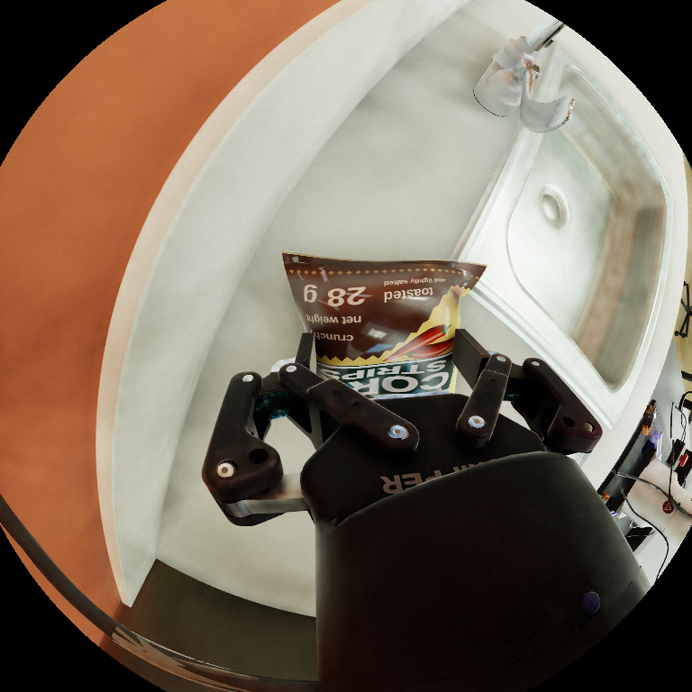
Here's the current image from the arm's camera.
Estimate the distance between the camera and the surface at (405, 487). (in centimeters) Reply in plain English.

I'd say 6.2 cm.

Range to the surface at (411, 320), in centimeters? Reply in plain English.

The camera is 13.8 cm from the surface at (411, 320).

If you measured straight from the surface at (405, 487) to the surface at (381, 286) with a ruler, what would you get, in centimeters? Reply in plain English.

It's about 9.8 cm.

